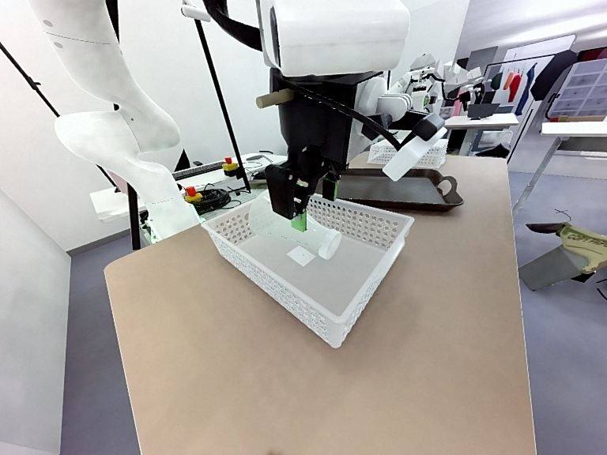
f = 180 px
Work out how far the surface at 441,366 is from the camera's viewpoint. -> Roughly 18.0 centimeters.
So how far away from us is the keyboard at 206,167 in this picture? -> Roughly 131.3 centimeters.
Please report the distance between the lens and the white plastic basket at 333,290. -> Roughly 26.4 centimeters.
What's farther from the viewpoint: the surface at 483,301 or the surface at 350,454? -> The surface at 483,301.
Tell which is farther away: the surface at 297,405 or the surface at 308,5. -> The surface at 297,405.
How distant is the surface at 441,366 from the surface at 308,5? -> Roughly 29.5 centimeters.
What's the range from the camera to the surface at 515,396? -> Roughly 15.8 centimeters.
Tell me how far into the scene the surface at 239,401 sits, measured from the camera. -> Roughly 17.1 centimeters.
